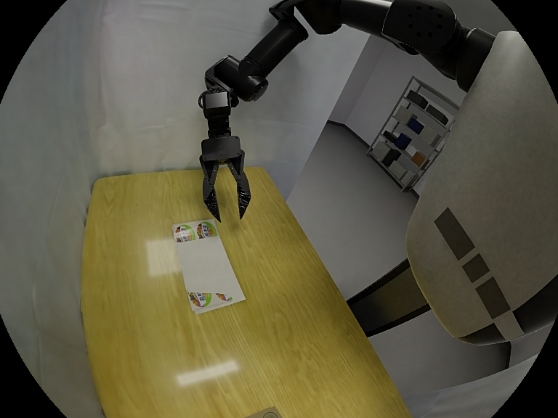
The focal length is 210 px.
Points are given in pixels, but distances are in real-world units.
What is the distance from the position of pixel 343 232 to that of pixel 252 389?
66.15 inches

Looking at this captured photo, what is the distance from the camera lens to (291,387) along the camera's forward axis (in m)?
0.296

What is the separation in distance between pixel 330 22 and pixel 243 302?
0.646 metres

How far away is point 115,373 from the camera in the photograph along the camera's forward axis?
0.641ft

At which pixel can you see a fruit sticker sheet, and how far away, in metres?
(208, 255), 0.442 metres

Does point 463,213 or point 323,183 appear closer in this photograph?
point 463,213

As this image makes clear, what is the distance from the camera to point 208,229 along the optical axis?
19.24 inches

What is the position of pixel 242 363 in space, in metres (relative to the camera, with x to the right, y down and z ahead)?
(-0.069, 0.292, 0.307)

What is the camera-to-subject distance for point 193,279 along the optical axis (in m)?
0.390

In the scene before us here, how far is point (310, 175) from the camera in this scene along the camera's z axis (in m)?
2.304

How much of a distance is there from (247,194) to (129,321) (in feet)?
1.170

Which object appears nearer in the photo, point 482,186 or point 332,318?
point 482,186

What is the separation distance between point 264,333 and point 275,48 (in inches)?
24.07

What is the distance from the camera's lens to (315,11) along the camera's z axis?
0.949 ft

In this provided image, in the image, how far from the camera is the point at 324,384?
31.1 cm

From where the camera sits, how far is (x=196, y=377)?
0.258 m

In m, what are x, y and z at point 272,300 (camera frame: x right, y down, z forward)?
(-0.015, 0.202, 0.424)

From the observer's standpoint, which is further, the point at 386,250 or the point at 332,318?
the point at 386,250
